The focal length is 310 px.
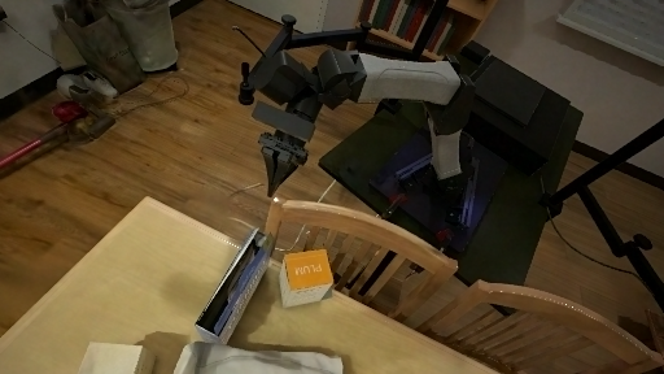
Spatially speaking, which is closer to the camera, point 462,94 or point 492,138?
point 462,94

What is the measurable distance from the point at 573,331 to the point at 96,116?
87.52 inches

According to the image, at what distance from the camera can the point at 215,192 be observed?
5.379 ft

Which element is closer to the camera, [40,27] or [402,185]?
[402,185]

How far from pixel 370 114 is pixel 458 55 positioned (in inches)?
35.70

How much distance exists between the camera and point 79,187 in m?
1.484

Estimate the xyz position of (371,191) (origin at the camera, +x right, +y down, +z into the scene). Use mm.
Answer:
(111, 13, 868)

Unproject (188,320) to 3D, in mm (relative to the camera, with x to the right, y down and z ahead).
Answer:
(-287, 266, 618)

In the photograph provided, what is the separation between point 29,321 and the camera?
0.558 metres

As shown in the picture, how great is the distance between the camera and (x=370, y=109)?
7.707ft

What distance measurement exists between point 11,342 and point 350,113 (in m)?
2.035

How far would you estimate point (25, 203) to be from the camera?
1386 millimetres

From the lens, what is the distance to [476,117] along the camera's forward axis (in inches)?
41.47

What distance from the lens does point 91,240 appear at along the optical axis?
4.466 feet

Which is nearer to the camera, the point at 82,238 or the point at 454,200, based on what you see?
the point at 454,200

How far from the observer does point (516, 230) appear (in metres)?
0.911

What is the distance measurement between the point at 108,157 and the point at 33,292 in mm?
694
